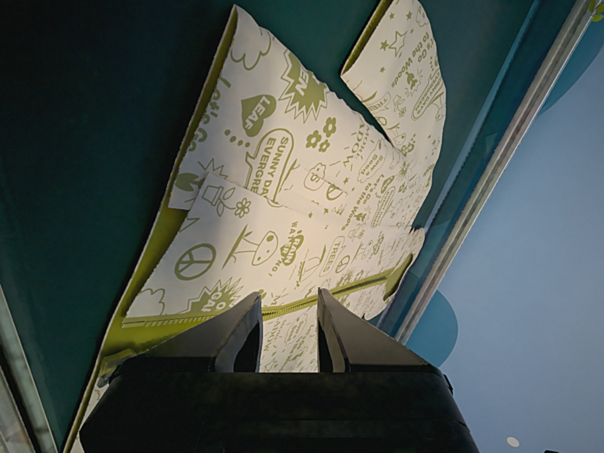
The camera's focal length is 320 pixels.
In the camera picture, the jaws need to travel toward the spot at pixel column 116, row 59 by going up.
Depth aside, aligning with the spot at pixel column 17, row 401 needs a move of 23.0 cm to the left and 14.6 cm down.
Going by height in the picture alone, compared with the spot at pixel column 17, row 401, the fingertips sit higher.
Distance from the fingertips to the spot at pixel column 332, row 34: 18.3 cm.
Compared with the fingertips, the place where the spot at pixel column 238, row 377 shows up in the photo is lower.
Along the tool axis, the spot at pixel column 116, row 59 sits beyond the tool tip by 2.5 cm.
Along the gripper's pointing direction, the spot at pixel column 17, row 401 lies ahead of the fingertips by 6.7 cm.
